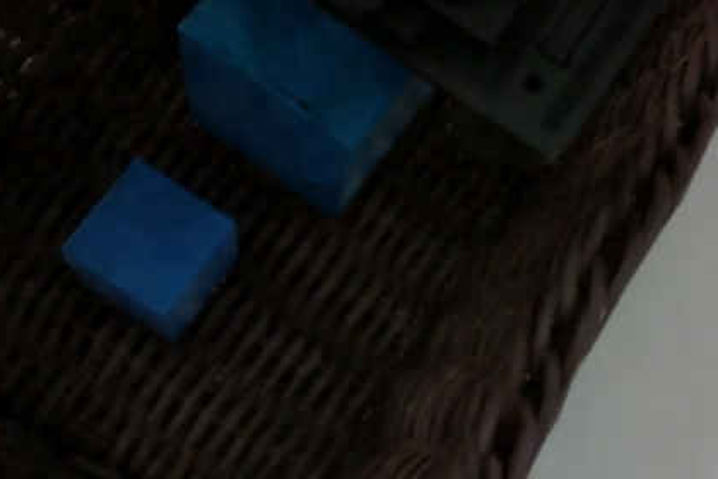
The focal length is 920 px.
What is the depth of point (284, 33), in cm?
21.3
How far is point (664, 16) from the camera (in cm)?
27.8
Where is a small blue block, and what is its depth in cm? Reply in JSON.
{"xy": [144, 228], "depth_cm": 21.7}
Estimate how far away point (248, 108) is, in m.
0.224
